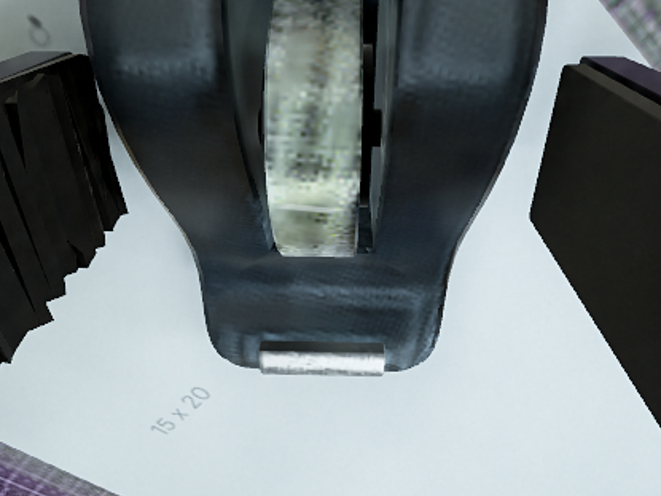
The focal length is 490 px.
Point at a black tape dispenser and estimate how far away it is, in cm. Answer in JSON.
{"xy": [325, 27], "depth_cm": 5.9}
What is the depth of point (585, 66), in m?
0.072
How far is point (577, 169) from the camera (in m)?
0.068
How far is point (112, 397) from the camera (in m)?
0.153
